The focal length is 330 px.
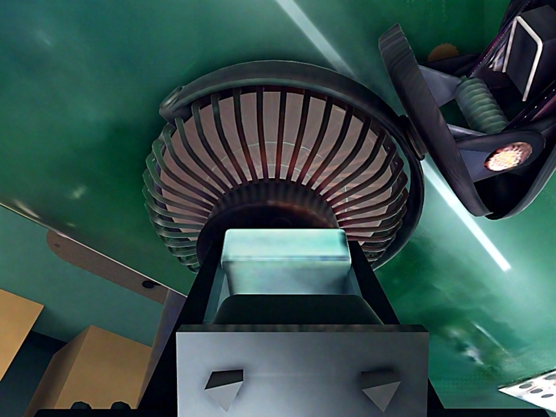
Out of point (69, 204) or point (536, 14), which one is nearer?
point (536, 14)

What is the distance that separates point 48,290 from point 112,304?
11.06 inches

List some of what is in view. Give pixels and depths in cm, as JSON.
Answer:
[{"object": "white sheet", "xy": [540, 387], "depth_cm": 44.9}]

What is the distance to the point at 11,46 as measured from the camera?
0.16m

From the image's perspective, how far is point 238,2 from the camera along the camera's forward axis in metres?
0.15

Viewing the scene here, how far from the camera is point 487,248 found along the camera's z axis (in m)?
0.26

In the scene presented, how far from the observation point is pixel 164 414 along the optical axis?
64 mm

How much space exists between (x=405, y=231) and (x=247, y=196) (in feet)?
0.33

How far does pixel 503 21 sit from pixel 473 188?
0.232ft

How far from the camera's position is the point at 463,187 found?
0.14 m

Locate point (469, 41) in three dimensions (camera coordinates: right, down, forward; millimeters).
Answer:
(93, -81, 163)

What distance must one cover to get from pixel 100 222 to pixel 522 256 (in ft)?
1.08

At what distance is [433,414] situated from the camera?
0.06 meters

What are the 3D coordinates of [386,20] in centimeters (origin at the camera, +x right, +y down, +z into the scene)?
(5.1, -8.8, 15.6)

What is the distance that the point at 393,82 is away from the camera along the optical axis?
0.388 feet

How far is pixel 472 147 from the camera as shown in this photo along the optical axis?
127 millimetres

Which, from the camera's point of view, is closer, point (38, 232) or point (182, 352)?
point (182, 352)

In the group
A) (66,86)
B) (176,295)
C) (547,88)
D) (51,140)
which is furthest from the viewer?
(176,295)
